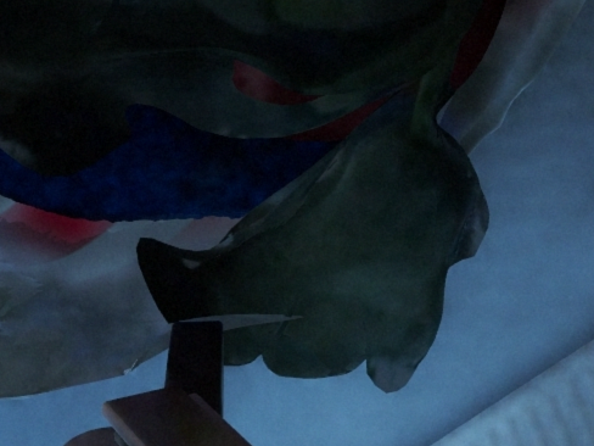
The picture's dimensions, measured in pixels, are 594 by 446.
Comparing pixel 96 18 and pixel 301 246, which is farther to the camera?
pixel 301 246

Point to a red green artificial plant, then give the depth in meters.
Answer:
[391,23], 0.210 meters

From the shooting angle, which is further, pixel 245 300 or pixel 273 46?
pixel 245 300

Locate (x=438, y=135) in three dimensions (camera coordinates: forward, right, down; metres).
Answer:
(0.228, 0.028, -0.017)

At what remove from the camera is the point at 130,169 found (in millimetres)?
262

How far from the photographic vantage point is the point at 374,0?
20.8 centimetres

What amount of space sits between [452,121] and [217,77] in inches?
2.11

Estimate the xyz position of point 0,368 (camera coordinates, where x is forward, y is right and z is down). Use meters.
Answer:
(0.212, -0.056, 0.028)

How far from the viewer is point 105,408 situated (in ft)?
0.380

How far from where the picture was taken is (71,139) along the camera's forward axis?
221 millimetres

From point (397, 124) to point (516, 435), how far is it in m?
0.111

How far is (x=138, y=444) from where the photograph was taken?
0.109 meters

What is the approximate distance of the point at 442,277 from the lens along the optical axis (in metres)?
0.247

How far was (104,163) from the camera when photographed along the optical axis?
26.2 centimetres

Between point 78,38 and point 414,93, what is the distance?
6.3cm

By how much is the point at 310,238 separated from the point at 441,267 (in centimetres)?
3.4

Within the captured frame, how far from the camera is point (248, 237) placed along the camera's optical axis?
22.5cm

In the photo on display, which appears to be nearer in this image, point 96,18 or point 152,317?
point 96,18
